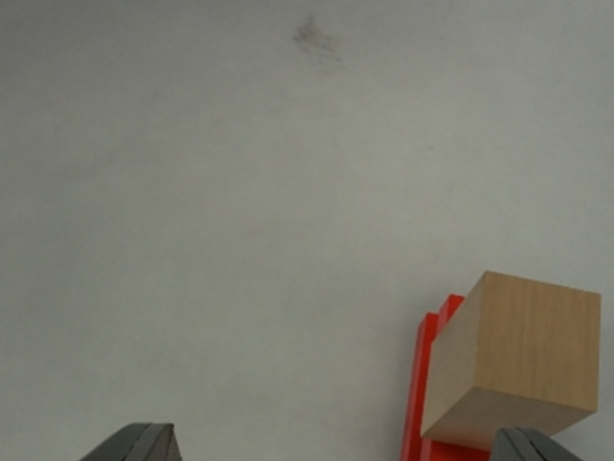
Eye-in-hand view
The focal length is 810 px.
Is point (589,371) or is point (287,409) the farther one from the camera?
point (287,409)
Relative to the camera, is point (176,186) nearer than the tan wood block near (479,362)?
no
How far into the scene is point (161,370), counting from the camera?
23.0 centimetres
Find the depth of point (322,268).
24.7 centimetres
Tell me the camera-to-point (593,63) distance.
28.9 centimetres
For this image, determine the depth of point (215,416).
22.5 centimetres
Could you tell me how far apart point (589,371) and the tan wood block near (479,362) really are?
2.2 centimetres
